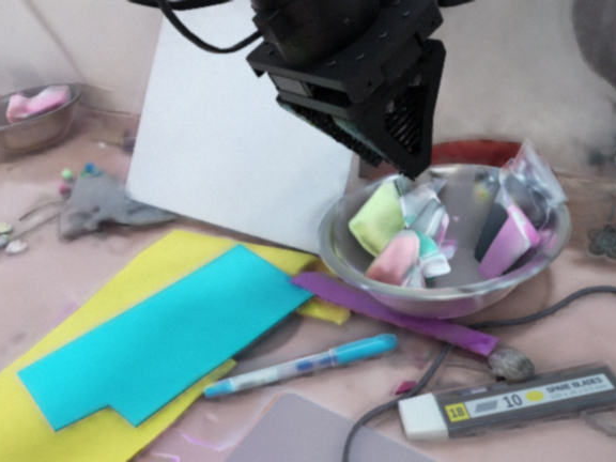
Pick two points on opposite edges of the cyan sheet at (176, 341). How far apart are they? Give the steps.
Actual size ≈ 19.6 cm
Edge pixels: (46, 417), (289, 276)
Apparent size = √((289 − 46)² + (417 − 276)²) = 281 px
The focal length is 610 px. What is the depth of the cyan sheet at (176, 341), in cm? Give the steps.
Depth = focal length × actual size / apparent size = 610 × 19.6 / 281 = 42.5 cm
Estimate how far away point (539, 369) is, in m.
0.366
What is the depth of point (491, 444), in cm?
32.8
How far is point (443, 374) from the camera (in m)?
0.375
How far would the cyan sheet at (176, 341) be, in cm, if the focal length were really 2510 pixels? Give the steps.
Depth = focal length × actual size / apparent size = 2510 × 19.6 / 281 = 175.1 cm
